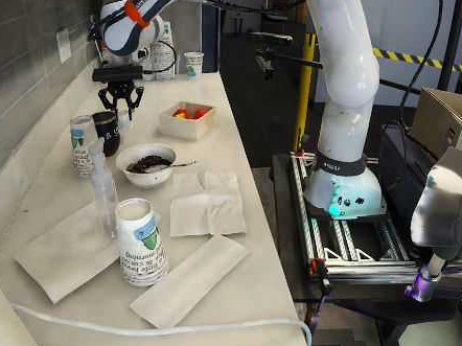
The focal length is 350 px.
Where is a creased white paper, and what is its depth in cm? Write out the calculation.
Location: (190, 207)
Edges: (170, 204), (242, 201)
Size in pixels = sqrt((242 - 170)^2 + (204 - 201)^2) = 72 px
Physical size: about 16.1 cm
Distance from the camera = focal length * physical size / size in pixels = 350 * 16.1 / 72 = 78.3 cm
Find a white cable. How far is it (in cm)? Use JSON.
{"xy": [62, 320], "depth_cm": 37.4}
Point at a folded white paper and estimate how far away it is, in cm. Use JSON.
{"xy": [181, 293], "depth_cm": 55.3}
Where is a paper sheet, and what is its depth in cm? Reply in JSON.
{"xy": [84, 255], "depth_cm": 60.5}
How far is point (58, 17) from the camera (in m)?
0.969
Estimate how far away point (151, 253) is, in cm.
54.6
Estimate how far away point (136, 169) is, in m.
0.820
